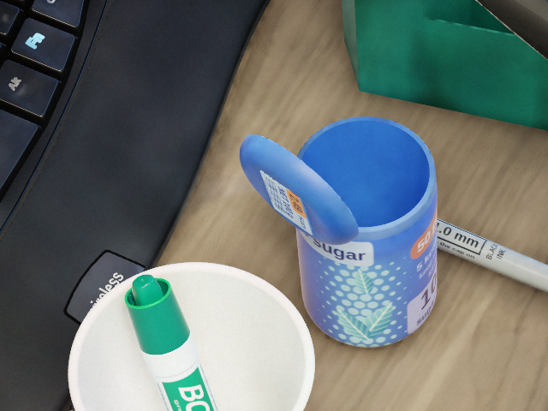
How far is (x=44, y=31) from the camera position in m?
0.969

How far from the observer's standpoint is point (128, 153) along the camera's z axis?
947mm

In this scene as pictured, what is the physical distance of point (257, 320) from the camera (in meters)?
0.820

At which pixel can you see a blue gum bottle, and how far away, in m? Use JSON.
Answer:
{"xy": [378, 205], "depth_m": 0.912}

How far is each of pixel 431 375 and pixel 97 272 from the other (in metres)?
0.146

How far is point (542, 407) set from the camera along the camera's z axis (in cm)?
89.1

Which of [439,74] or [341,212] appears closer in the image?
[341,212]

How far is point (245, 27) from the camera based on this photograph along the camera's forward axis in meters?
0.993

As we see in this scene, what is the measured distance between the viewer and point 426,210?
84.6 cm

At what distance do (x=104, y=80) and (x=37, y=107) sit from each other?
34 mm

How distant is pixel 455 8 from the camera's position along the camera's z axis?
3.105 ft

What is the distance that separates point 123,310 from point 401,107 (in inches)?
8.62

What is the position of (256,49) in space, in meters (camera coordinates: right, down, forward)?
(-0.008, -0.072, 1.005)

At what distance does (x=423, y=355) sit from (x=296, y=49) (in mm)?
172

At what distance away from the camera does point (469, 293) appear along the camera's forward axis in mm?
924

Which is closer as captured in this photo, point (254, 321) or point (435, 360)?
point (254, 321)

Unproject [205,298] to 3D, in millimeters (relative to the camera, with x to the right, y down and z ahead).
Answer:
(-26, 35, 822)

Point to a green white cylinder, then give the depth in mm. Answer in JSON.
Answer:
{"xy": [176, 379], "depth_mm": 809}

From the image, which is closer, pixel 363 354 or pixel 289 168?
pixel 289 168
